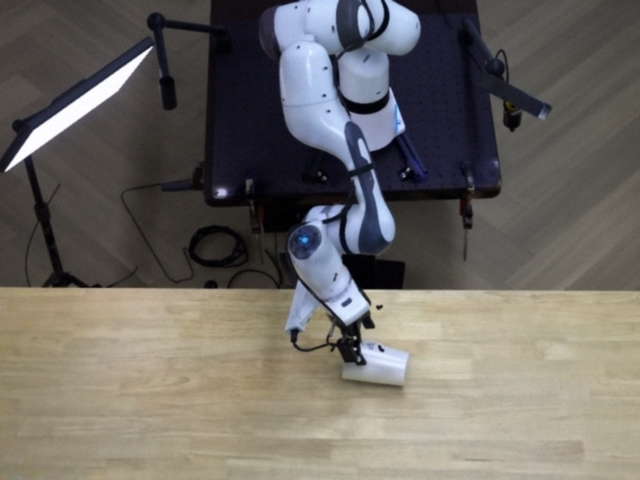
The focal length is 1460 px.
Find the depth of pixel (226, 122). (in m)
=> 3.46 m
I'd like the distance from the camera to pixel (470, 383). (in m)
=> 3.03 m
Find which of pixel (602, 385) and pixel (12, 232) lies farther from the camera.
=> Pixel (12, 232)
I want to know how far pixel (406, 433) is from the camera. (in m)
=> 2.95 m
